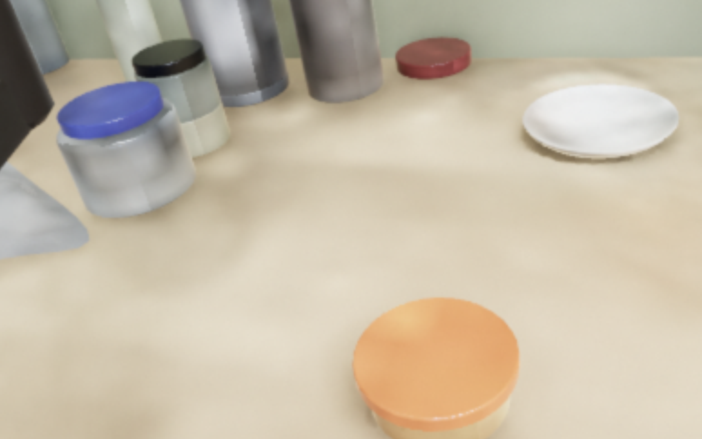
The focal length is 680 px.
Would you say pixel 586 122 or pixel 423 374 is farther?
pixel 586 122

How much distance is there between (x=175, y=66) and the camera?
0.540 metres

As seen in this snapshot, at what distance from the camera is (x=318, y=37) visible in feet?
1.956

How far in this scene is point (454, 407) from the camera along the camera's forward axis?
0.284m

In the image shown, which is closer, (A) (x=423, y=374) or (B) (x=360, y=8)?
(A) (x=423, y=374)

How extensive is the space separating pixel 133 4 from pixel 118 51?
0.055m

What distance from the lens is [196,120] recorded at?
0.566 meters

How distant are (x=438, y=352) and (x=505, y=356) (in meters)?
0.030

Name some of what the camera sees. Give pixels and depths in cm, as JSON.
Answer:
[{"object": "small white dish", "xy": [592, 118], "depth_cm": 52.5}, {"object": "red lid", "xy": [441, 62], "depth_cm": 63.4}, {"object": "small round container", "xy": [450, 372], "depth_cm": 30.0}]

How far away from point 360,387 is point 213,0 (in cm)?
41.8

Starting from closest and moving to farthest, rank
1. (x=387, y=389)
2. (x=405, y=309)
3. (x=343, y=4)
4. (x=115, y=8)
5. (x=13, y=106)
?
(x=13, y=106) < (x=387, y=389) < (x=405, y=309) < (x=343, y=4) < (x=115, y=8)

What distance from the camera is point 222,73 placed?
63.9 cm

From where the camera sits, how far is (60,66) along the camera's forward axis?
842mm

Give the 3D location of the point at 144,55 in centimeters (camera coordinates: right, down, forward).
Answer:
(-17.0, -13.5, 56.2)

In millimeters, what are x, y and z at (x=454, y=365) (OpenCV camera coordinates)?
(47, 65, 303)

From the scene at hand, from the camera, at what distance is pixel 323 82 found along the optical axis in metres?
0.621

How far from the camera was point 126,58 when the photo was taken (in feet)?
2.403

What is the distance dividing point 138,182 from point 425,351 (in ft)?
0.927
